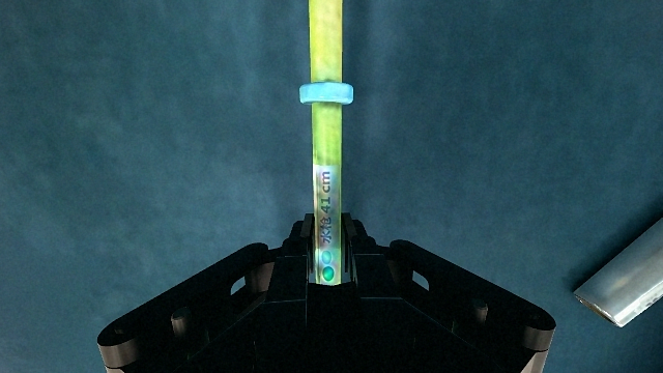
Measured from the fingertips, the shiny silvery roll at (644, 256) is 11.9 in away.
